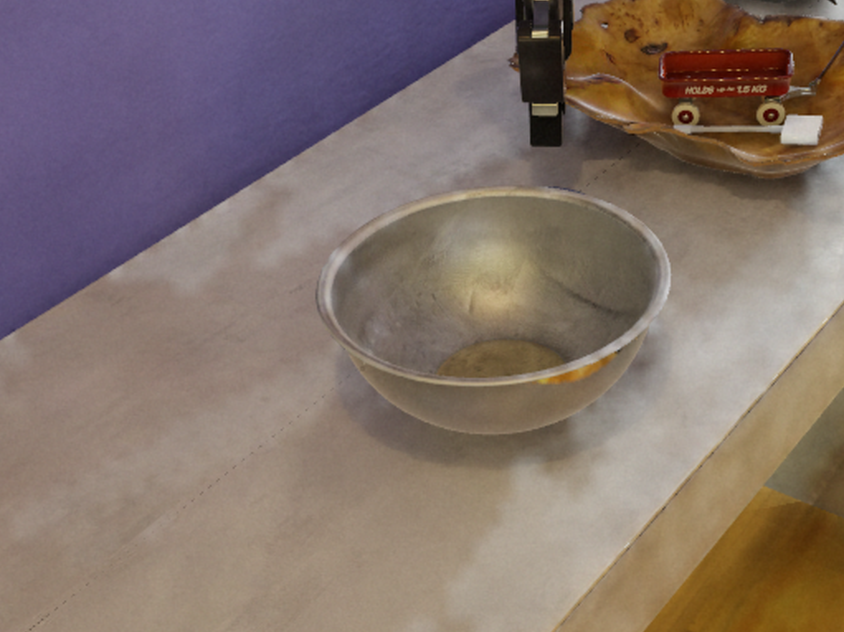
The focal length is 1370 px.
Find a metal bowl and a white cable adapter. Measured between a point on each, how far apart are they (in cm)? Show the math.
Metal bowl: at (415, 296), depth ≈ 84.3 cm
White cable adapter: at (791, 126), depth ≈ 100.2 cm
Gap in the image plane ≈ 29.6 cm
Depth gap = 100.2 − 84.3 = 15.9 cm
Distance = √(gap in the image plane² + depth gap²) = √(29.6² + 15.9²) = 33.6 cm
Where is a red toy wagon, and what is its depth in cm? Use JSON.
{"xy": [744, 65], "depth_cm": 105.3}
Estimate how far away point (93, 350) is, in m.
0.877
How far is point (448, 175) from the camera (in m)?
1.028
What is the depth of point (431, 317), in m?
0.845
